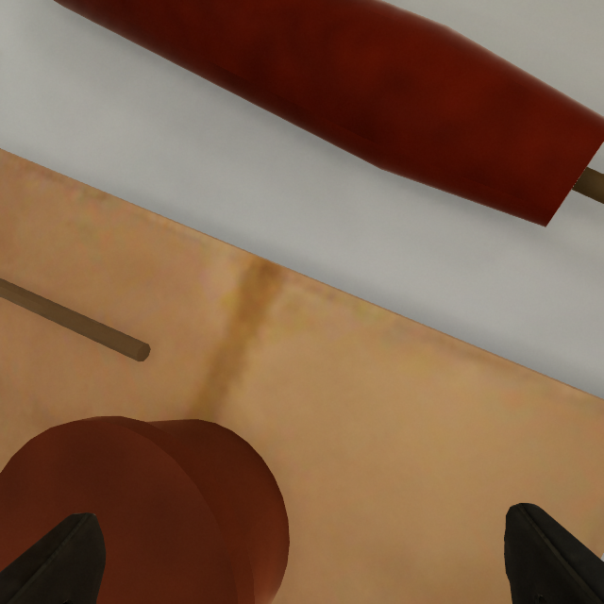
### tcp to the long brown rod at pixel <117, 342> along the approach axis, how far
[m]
~0.123 m.

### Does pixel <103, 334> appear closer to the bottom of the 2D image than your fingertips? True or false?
False.

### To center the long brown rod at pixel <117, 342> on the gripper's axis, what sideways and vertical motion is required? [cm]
8.7 cm to the left, 3.2 cm down.

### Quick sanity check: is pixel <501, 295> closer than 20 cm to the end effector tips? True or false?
True.

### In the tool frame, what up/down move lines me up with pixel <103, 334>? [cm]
3.0 cm down.

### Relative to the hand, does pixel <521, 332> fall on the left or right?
Right.

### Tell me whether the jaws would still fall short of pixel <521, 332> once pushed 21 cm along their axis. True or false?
False.

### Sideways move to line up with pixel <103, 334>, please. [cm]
9.5 cm to the left.

